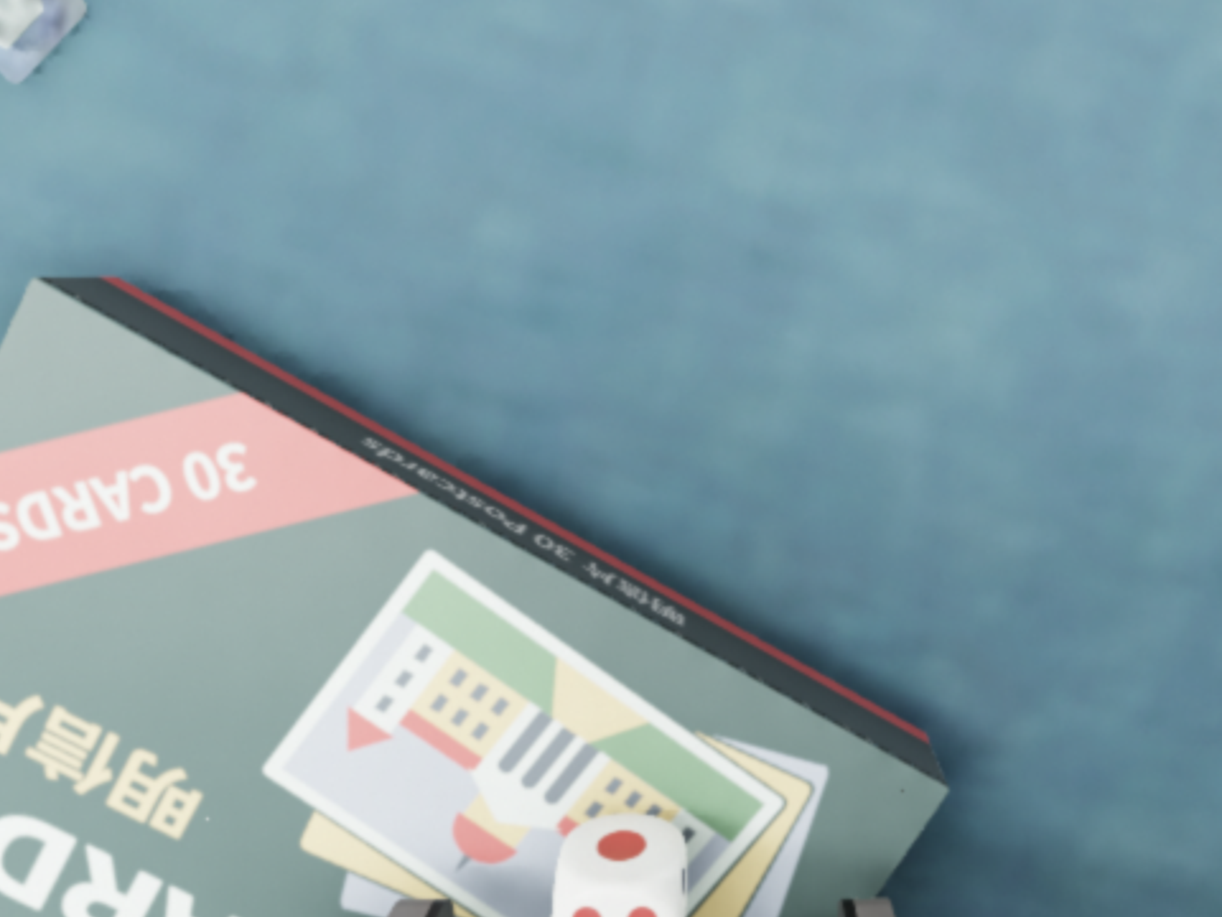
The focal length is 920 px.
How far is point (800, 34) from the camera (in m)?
0.133
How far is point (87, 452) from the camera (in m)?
0.126
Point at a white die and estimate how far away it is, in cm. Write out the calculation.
Position in the image: (609, 872)
Endpoints: (553, 905), (686, 905)
Span in pixels = 686 - 553 = 133 px
Actual span: about 1.7 cm
Depth = focal length * actual span / span in pixels = 920 * 1.7 / 133 = 11.8 cm
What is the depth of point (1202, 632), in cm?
14.9
